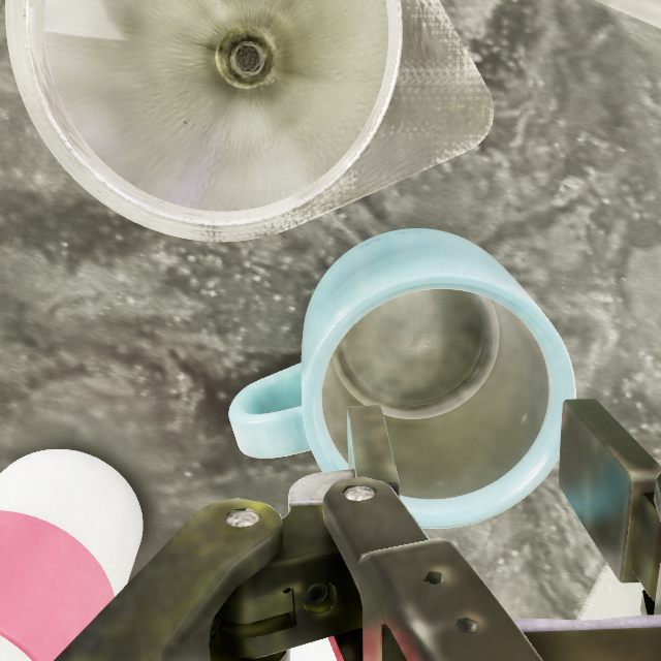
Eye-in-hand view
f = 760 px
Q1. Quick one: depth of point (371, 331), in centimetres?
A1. 29.7

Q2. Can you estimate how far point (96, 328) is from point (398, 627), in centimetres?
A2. 24.7

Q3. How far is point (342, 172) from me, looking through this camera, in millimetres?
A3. 209

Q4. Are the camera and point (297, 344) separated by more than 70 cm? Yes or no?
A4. no

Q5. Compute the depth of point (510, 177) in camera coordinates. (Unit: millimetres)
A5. 291

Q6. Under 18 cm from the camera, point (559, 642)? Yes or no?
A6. yes

